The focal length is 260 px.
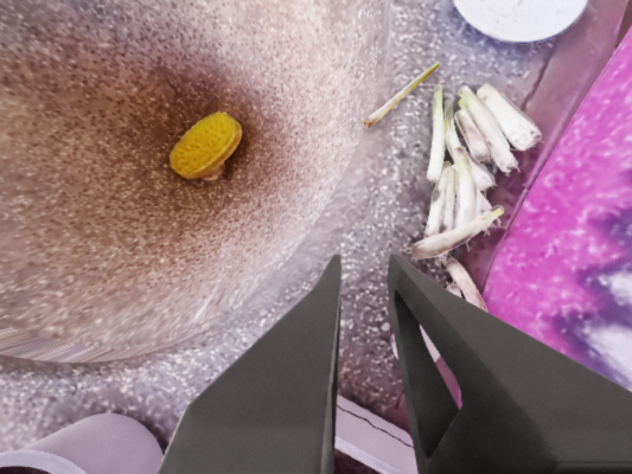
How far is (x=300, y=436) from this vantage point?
1.23 inches

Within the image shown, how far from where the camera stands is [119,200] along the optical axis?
15.65 inches

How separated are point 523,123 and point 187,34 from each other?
45.0 cm

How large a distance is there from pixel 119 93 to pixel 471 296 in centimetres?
52.6

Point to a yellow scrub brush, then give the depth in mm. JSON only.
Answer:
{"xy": [211, 129], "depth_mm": 414}

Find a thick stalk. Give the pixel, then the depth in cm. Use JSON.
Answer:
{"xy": [511, 127], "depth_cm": 17.3}

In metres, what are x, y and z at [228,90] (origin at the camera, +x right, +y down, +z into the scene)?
(-0.136, -0.236, 0.430)

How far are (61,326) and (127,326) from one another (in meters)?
0.053

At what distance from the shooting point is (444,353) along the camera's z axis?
5.4cm

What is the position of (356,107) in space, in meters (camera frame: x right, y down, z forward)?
(0.043, -0.131, 0.258)

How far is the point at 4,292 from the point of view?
0.259 meters

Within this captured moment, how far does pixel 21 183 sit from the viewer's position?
339 millimetres

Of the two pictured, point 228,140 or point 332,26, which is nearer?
point 332,26

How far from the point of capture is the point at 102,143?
40.6cm

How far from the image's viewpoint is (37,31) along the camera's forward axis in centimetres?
34.3

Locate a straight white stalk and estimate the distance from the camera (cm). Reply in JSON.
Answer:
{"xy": [436, 170], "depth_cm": 17.8}

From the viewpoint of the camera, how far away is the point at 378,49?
0.227 meters

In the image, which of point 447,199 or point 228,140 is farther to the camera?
point 228,140

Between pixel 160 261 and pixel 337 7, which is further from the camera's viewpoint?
pixel 160 261

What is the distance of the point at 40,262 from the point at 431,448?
15.46 inches
